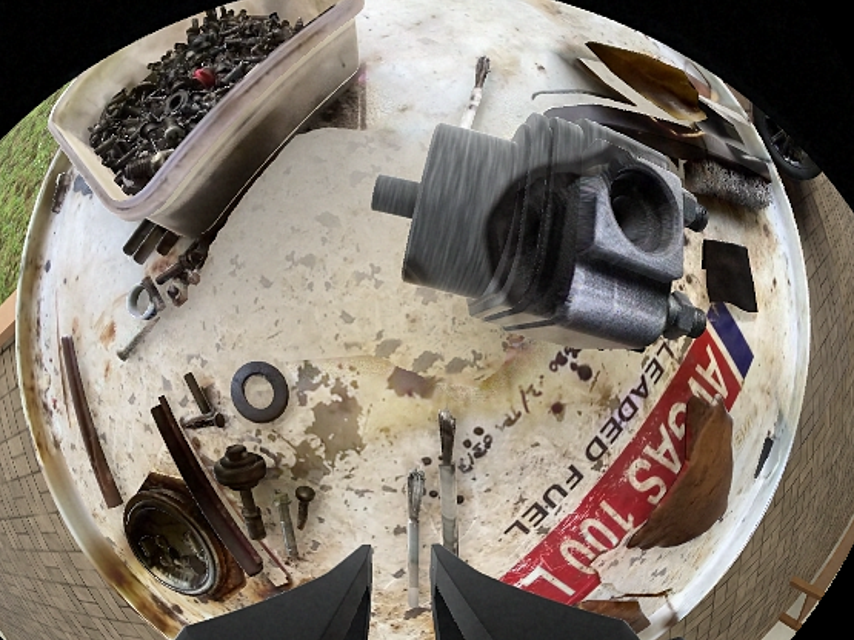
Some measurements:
How far must the end effector travel sideways and vertically to aim directly at pixel (134, 59)? In cm, please. Answer in JSON. Use signs: + is right and down.
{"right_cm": -16.7, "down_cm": -24.0}
which way to nudge the arm for the thin reddish-brown tube at (83, 413), left or right
Answer in JSON.
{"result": "left"}
Is the dark reddish-brown bar at (190, 473) less than 23 centimeters from the gripper's fingertips? Answer in JSON.
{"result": true}
distance left right from fingers to the brush at (482, 70)? In cm, please. Answer in JSON. Count right as positive.
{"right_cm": 4.7}
Could you tell me the side and height adjustment to line the gripper up with pixel (106, 97)? In cm, please. Answer in JSON. Positive means right and down.
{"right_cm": -18.6, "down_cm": -21.7}
How far away along the pointing direction is the brush at (482, 70) from the gripper fingertips? In cm, please. Answer in JSON.
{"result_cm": 6.0}
How far forward must the end effector still travel before its fingertips come level with the thin reddish-brown tube at (83, 413)? In cm, please. Answer in JSON.
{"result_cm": 4.9}
What move in the plane perpendicular to the gripper's axis makes the tool tip face pixel (306, 39) head-on? In cm, please. Answer in JSON. Positive means right and down.
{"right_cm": -3.8, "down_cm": -19.2}
